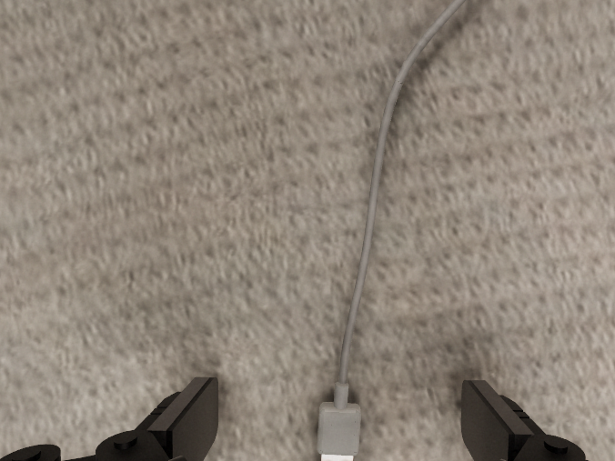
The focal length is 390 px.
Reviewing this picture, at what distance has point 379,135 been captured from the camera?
0.133 metres

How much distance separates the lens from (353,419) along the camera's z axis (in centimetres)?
13.4

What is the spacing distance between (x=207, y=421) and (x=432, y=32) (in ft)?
0.477

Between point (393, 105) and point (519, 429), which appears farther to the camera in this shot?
point (393, 105)

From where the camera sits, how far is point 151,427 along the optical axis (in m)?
0.103

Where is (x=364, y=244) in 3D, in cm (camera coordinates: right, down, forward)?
(2.1, 0.5, 13.7)

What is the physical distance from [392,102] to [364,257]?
0.054 metres

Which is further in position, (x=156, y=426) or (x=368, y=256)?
(x=368, y=256)

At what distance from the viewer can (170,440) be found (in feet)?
0.332

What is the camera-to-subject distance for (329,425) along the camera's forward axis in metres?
0.135

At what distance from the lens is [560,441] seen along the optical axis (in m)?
0.086

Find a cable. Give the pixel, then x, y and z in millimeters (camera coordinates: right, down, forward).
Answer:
(385,125), at (27, -36, 131)

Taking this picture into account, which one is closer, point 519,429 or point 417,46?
point 519,429

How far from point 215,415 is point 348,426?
0.151ft

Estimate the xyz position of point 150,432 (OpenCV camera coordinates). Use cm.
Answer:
(-3.8, 5.0, 9.9)

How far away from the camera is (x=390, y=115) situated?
0.429ft

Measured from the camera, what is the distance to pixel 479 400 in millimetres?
114

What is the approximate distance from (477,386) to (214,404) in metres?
0.088

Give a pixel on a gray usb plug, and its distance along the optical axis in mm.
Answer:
(343, 445), 135 mm
